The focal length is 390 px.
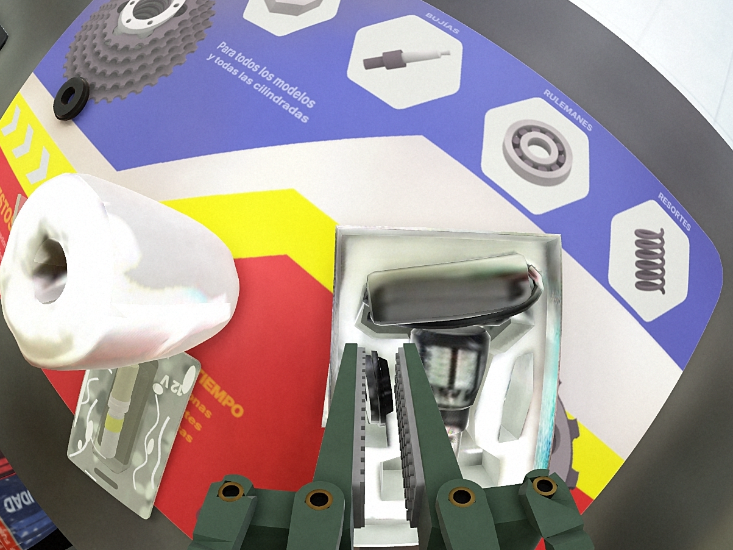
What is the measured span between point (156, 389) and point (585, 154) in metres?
0.307

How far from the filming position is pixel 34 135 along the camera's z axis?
0.237 metres

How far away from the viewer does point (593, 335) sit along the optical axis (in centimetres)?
20.1

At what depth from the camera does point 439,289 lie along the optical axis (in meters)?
0.161

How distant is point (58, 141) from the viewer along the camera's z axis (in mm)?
234

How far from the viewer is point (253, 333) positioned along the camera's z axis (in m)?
0.212

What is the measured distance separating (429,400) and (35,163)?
0.349 metres

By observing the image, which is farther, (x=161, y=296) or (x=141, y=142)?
(x=141, y=142)

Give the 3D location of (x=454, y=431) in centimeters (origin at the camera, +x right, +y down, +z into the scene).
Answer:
(4.0, 7.2, 16.5)

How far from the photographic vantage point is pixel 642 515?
7.45 inches

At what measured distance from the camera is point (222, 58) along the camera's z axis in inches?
9.03

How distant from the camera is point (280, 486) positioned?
0.668 feet

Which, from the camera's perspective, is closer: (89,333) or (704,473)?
(89,333)

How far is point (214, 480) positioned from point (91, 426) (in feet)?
0.327

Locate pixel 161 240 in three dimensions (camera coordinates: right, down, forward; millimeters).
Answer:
(-75, -12, 128)

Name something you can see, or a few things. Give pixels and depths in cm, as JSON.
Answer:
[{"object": "dark rounded block", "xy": [507, 296], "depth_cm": 15.6}, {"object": "black ring", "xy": [79, 85], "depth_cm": 22.7}]

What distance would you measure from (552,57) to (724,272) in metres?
0.203

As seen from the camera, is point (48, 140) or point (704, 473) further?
point (48, 140)
